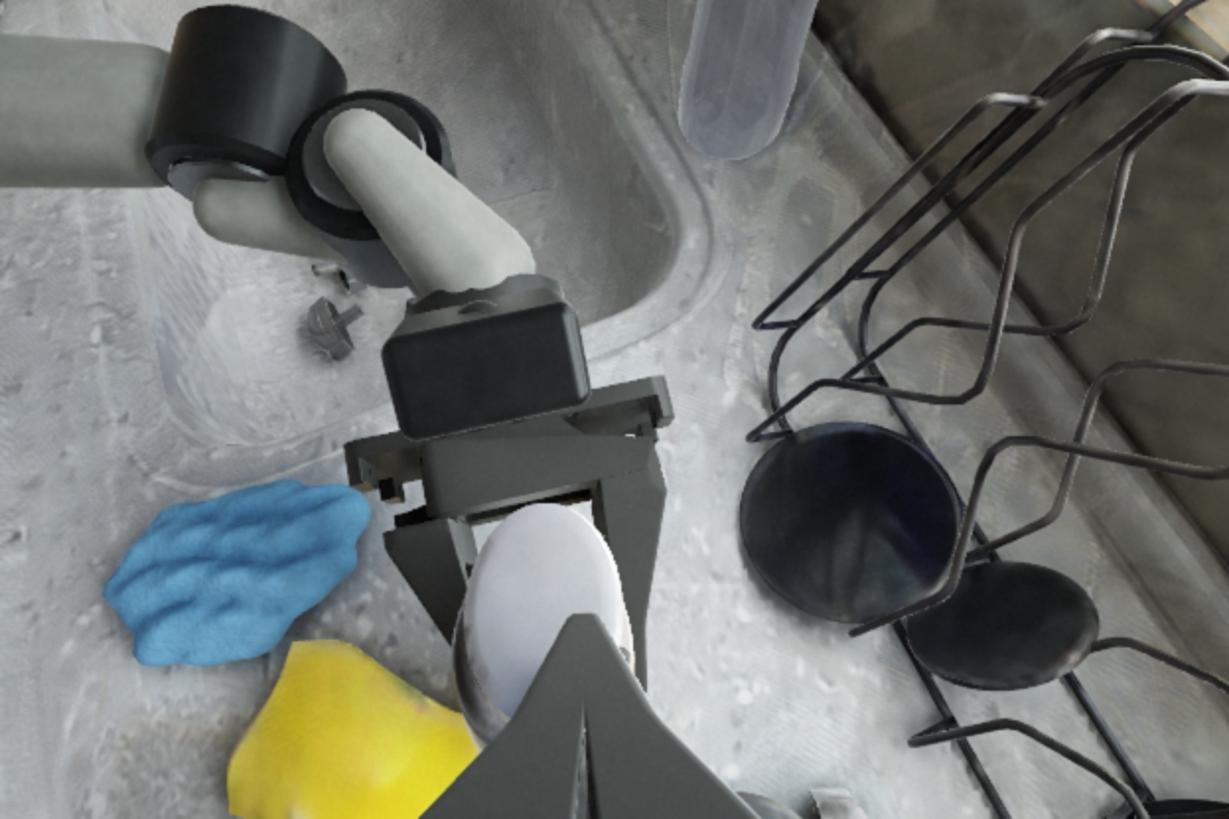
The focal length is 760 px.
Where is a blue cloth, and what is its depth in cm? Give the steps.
Location: (233, 551)
Endpoints: (112, 605), (354, 546)
Span in the image = sqrt((354 - 112)**2 + (605 - 546)**2) = 249 px
Real span ~ 11.2 cm
Depth = focal length * real span / span in the image = 760 * 11.2 / 249 = 34.2 cm
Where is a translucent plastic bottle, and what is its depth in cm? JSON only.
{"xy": [774, 8], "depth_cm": 35.8}
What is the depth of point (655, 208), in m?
0.471
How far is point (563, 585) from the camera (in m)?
0.132
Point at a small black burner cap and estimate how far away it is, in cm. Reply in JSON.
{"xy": [1016, 614], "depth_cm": 30.5}
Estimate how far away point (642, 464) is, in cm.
22.4
